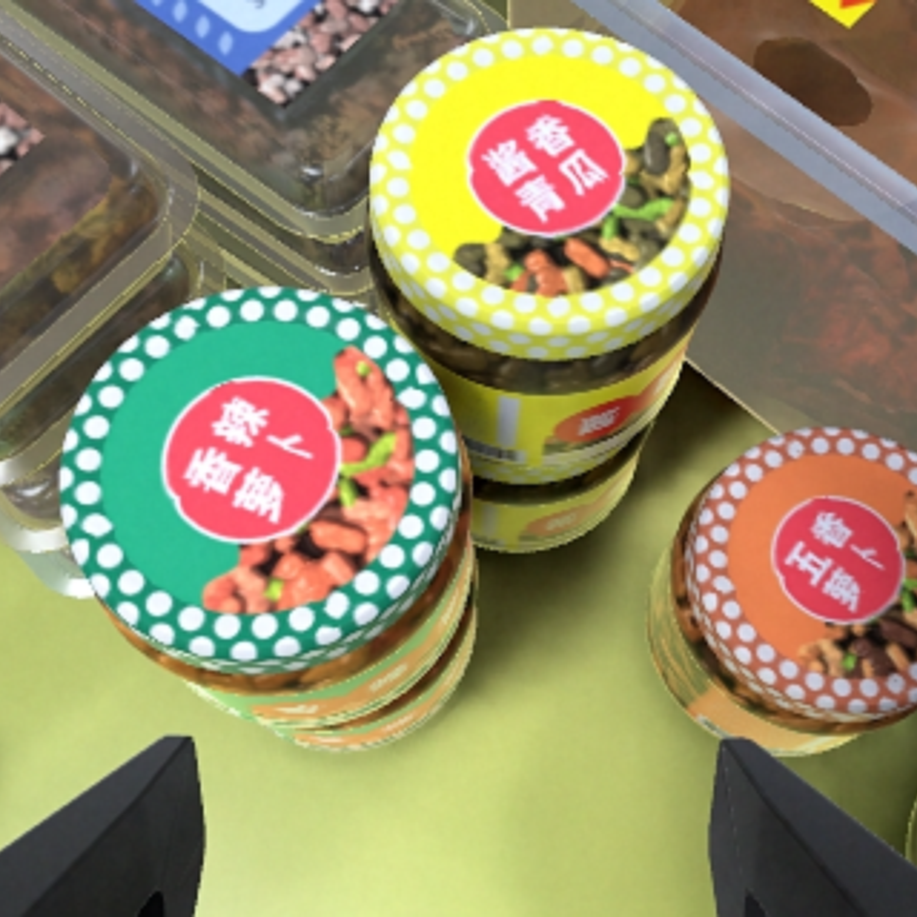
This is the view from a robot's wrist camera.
Which direction and how far sideways to align the fingertips with the orange lidded jar at (x=766, y=726) (cm)? Answer in JSON. Use signs: + is right.
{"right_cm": 10.1}
Say whether the yellow lidded jar at (x=577, y=242) is less than 40 cm from the pincer tips. Answer in JSON.
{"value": true}
How far to go forward till I'm level with the orange lidded jar at (x=766, y=726) (cm)? Answer in JSON.
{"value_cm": 22.9}
Say the move that gets the fingers lined up with the spot at (x=265, y=806). Answer in cm. Answer in JSON. Count right and up as positive.
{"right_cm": -8.0, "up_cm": -23.1}
Estimate the gripper-frame move that brings the fingertips to the spot at (x=488, y=216). Answer in cm. Answer in JSON. Positive means right and up and forward.
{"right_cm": 0.5, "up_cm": 0.8, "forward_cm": 21.0}
How far would my fingertips travel in a straight line to get to the green lidded jar at (x=408, y=649) (cm)? Answer in JSON.
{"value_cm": 19.1}
Estimate how far the spot at (x=606, y=348) sits to the left or right of the gripper tips. Answer in cm. Answer in JSON. Use signs: + is right.
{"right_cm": 3.6}
Is the spot at (x=265, y=806) beyond where the jaws end up after a 10 cm advance along their pointing direction? Answer in JSON.
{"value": true}
